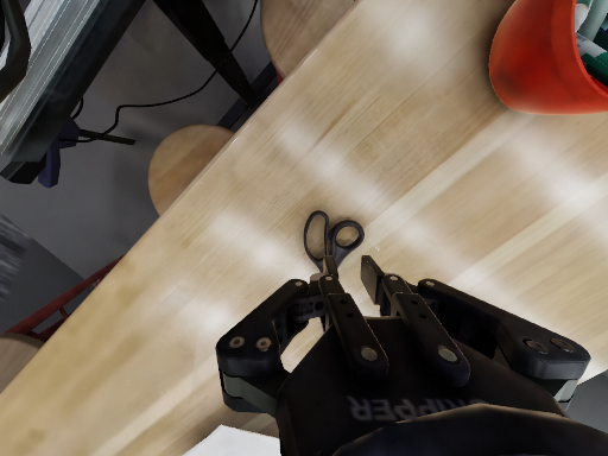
**Can you tell me the distance from the gripper's fingers to the scissors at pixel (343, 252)? Answer in a sentence.**
The straight-line distance between the gripper tips and the scissors is 72 mm.

**hand lined up w/ pixel (303, 189) to within 50 mm? Answer yes or no.**
No

**Is pixel (570, 304) on the gripper's right or left side? Answer in a sentence.**
To line up with pixel (570, 304), the gripper must shift right.

**What's the sideways correction so the jaws line up with pixel (544, 18)? Answer in a sentence.**
Centering the tool tip on pixel (544, 18) calls for a sideways translation of 127 mm to the right.

**Does the hand have to go higher or lower in its camera image to point at pixel (544, 18)? Answer in a sentence.**
In image space, the end effector points at pixel (544, 18) after moving up.

